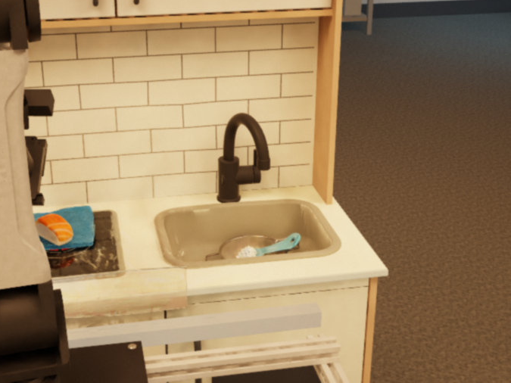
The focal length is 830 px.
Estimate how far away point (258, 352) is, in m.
0.837
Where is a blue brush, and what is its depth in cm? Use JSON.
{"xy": [255, 251], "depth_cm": 118.0}
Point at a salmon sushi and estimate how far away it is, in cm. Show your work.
Position in the image: (62, 235)
Edges: (37, 219), (71, 238)
Size in the image = sqrt((71 - 37)^2 + (238 - 219)^2) = 39 px
True size ≈ 5.4 cm
Distance from the camera = focal length * true size / size in the image = 830 * 5.4 / 39 = 114.9 cm
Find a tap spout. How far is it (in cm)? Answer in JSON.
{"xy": [230, 141], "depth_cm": 121.6}
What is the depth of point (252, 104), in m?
1.240
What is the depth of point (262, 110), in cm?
124.7
